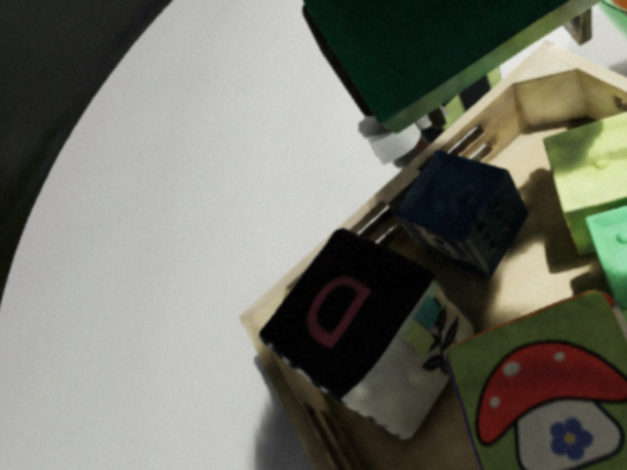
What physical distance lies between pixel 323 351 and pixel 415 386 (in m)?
0.056

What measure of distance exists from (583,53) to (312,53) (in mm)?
288

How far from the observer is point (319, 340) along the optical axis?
0.297m

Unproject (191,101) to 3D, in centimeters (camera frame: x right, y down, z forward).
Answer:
(-14.8, -16.3, 67.2)

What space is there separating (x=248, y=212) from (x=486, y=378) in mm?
316

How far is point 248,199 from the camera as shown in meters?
0.524

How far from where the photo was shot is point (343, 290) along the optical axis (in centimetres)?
30.6

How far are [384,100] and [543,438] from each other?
171 millimetres

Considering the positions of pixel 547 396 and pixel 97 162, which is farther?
pixel 97 162

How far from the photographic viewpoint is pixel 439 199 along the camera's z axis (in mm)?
336

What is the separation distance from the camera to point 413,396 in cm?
30.5

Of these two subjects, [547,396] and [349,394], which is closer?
[547,396]

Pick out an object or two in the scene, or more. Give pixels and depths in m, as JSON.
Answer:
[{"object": "dark blue cube", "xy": [487, 213], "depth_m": 0.325}, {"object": "colourful cube", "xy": [575, 393], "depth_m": 0.220}, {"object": "black cube", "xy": [357, 311], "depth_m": 0.293}]

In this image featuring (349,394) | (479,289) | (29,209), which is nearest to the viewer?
(349,394)

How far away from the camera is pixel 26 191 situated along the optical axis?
972mm

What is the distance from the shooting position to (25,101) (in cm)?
91.6

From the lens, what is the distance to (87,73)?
958 mm

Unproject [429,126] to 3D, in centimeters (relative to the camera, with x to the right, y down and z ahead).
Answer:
(8.7, -8.2, 40.3)
